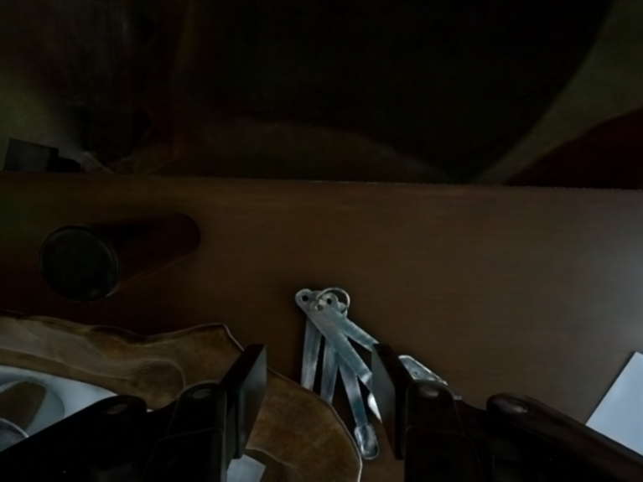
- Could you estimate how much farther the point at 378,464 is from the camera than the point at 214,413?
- approx. 15.4 centimetres
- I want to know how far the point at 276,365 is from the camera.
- approx. 20.3 centimetres
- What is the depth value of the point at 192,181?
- approx. 18.1 centimetres
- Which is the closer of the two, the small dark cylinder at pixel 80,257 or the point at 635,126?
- the small dark cylinder at pixel 80,257
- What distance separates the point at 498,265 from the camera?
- approx. 19.0 centimetres
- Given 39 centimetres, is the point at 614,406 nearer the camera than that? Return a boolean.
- true
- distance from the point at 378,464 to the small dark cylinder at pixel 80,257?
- approx. 24.2 centimetres
